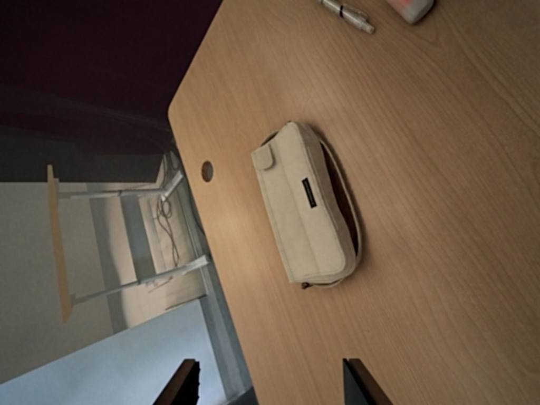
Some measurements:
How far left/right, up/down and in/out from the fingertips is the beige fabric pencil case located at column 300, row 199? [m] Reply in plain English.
To get to the beige fabric pencil case: 0.039 m to the right, 0.112 m up and 0.165 m forward.

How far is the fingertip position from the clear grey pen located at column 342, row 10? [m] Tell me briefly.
Estimated at 0.366 m.

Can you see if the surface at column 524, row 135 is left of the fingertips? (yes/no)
No

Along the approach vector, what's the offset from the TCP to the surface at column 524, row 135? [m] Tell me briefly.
0.057 m along the approach axis.

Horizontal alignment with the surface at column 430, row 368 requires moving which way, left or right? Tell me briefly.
Right, as far as I can tell.

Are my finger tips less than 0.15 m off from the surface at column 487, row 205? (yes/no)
No

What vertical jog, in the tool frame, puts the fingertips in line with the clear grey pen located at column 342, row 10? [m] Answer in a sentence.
The up/down offset of the clear grey pen located at column 342, row 10 from the tool axis, in gripper coordinates, is 0.336 m up.

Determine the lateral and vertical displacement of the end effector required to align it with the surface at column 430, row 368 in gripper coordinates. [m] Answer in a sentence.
The in-plane displacement from the gripper axis to the surface at column 430, row 368 amounts to 0.174 m to the right and 0.078 m down.

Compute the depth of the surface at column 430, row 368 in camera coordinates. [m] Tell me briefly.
Around 0.235 m.

